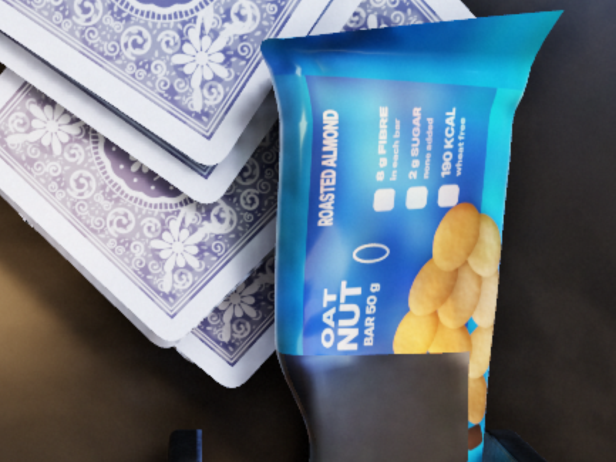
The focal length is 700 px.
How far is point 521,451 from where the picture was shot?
148 mm

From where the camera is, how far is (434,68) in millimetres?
133

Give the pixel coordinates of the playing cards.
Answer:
(177, 238)

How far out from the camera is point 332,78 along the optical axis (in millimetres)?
129

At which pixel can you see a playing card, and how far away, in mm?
(78, 100), 134 mm

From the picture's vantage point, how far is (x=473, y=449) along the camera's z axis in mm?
153

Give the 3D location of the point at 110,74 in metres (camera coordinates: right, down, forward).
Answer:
(-0.038, -0.030, 0.133)

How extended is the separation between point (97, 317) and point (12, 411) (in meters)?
0.031

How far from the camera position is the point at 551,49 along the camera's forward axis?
0.158 metres

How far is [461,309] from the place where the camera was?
0.144 metres

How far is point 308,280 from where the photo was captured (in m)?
0.137

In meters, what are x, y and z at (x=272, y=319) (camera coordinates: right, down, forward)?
(-0.008, 0.019, 0.151)

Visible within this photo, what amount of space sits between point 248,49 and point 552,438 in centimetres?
11.2

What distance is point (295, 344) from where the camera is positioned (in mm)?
141

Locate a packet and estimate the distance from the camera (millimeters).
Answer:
(426,191), 137 millimeters

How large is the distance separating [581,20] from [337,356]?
85 millimetres
